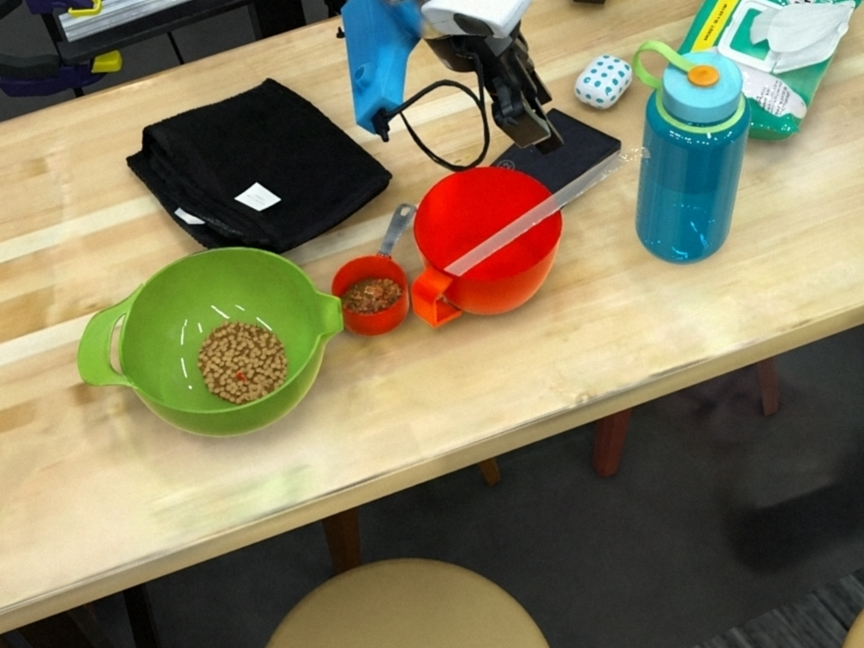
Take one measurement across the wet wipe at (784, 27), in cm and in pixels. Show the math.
Real span ≈ 8.8 cm
Opposite edges: (750, 27), (834, 27)
Span in the image = 834 − 750 = 84 px
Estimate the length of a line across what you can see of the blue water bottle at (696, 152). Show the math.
Real span ≈ 8.2 cm
Opposite edges: (650, 153), (744, 151)
Span in the image = √((744 − 650)² + (153 − 151)²) = 94 px
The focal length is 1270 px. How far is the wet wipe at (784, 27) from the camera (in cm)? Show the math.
Distance = focal length × real span / span in the image = 1270 × 8.8 / 84 = 133.0 cm
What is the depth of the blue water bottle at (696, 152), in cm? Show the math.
Distance = focal length × real span / span in the image = 1270 × 8.2 / 94 = 110.8 cm
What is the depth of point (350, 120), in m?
1.40
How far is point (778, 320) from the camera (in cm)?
120.0
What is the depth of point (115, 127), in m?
1.43
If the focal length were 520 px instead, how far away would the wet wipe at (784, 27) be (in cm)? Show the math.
Distance = focal length × real span / span in the image = 520 × 8.8 / 84 = 54.5 cm
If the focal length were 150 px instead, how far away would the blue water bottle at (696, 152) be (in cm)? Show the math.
Distance = focal length × real span / span in the image = 150 × 8.2 / 94 = 13.1 cm
